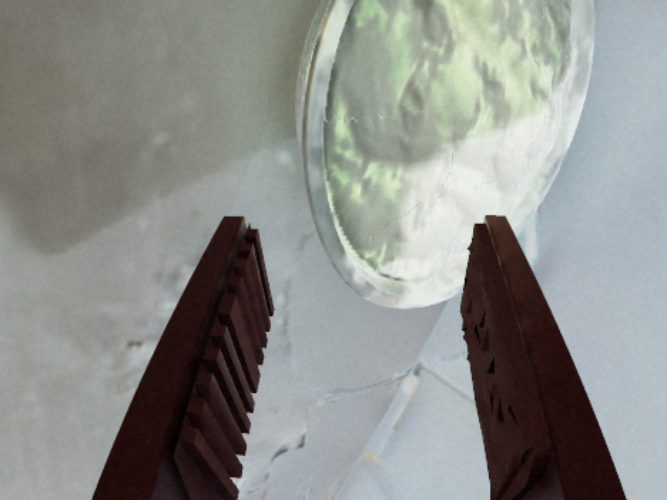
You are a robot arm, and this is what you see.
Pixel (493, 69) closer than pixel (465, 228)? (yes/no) Yes.
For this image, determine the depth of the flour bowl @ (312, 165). 4.0 in.
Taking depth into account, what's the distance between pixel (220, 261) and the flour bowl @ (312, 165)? 1.6 in.
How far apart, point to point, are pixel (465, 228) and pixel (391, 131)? 2.2 in.
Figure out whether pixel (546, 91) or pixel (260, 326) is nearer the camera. Pixel (260, 326).
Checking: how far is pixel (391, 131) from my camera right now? 4.6 in.
